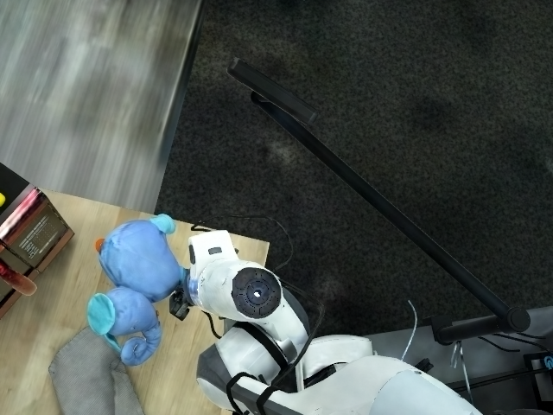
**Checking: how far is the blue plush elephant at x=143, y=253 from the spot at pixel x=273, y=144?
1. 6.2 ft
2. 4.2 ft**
2

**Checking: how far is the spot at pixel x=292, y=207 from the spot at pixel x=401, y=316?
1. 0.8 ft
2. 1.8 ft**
2

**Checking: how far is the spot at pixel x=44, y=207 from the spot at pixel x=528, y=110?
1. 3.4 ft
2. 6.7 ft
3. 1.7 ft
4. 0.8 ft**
2

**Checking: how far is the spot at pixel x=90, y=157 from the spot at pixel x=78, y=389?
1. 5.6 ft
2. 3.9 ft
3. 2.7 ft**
2

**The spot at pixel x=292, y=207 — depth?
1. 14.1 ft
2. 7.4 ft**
2

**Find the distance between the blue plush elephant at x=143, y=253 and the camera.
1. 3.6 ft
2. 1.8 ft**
1

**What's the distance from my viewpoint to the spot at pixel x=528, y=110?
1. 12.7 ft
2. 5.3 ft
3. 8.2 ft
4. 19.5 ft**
3

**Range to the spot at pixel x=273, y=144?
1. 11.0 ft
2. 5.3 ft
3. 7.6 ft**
3

